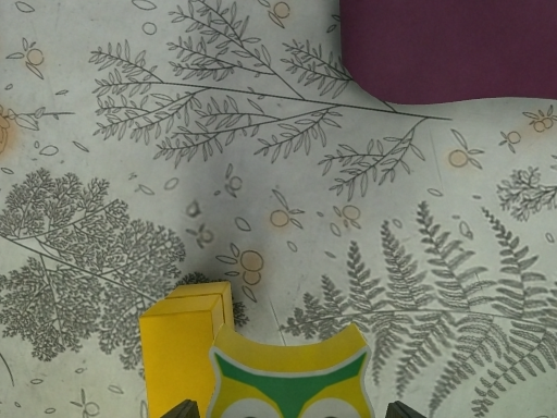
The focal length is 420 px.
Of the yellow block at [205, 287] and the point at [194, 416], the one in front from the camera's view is the point at [194, 416].
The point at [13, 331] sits 20.2 centimetres from the camera.
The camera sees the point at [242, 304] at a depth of 20.0 centimetres.
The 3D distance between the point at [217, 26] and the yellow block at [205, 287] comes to 12.1 centimetres.
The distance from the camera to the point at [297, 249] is 19.9 centimetres.
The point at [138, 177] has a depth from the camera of 19.9 centimetres.
